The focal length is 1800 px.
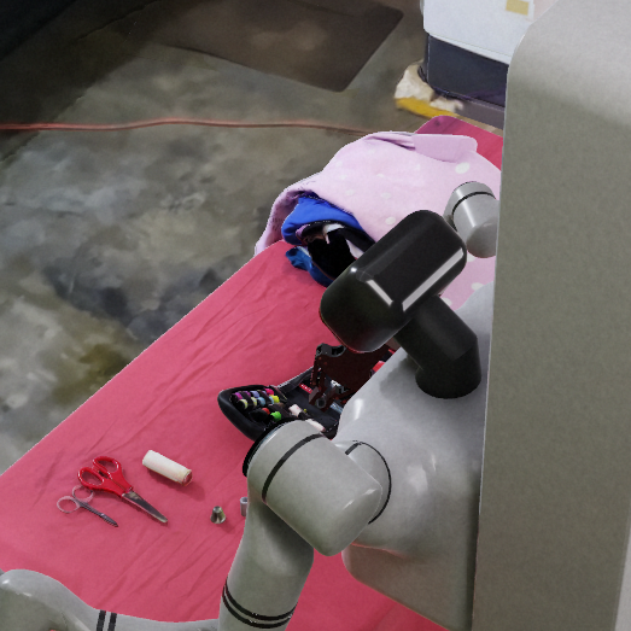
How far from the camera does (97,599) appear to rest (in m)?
2.119

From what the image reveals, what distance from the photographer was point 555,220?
140.5 cm

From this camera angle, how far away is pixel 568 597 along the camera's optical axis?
5.502 feet

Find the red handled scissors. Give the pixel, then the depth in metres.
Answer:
[115,484], 2.240 metres

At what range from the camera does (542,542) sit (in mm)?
1652

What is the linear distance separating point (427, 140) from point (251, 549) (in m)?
1.074

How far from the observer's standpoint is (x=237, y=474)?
2.259m

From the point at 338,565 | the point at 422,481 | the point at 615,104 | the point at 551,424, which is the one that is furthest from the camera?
the point at 338,565

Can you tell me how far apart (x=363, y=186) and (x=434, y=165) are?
11.1cm

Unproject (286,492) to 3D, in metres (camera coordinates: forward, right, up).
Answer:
(1.572, -0.025, -0.155)

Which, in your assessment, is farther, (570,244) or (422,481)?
(422,481)

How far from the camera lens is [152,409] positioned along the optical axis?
2.346 m

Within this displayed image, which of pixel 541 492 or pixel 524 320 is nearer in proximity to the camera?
pixel 524 320

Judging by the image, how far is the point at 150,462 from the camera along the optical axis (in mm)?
2252

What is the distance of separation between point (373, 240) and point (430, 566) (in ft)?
2.408

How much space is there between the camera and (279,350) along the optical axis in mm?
2423

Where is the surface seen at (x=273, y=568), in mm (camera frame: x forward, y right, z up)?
(1631, -38, -230)

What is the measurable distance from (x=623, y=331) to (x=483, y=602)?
43.8 cm
